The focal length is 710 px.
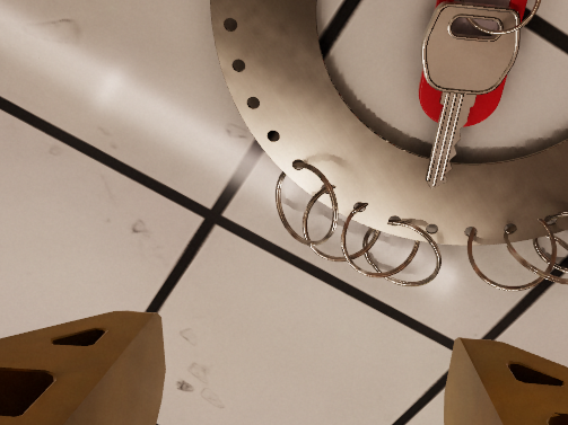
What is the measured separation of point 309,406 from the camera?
26.3cm

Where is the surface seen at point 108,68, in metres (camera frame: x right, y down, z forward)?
(-0.049, -0.041, 0.199)

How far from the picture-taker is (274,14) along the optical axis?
18.1 cm

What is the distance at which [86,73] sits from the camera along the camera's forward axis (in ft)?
0.658

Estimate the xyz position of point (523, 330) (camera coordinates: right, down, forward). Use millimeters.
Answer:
(79, 39, 234)

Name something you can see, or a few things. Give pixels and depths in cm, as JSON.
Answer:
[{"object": "silver key", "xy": [472, 18], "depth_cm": 17.3}]

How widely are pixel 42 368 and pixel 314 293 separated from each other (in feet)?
0.538

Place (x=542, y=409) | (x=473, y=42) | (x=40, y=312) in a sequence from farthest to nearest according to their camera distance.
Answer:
(x=40, y=312) > (x=473, y=42) > (x=542, y=409)

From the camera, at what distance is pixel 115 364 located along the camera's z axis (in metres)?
0.078

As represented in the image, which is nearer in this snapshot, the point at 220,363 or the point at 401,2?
the point at 401,2

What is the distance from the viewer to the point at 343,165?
202 millimetres

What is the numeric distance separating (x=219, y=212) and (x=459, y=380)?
13.9 centimetres

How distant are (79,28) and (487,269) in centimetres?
14.1

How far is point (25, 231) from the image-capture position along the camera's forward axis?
0.234 meters

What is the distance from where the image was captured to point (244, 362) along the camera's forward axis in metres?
0.255

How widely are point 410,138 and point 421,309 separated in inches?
2.48

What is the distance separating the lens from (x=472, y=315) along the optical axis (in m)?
0.232

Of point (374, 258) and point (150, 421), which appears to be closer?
point (150, 421)
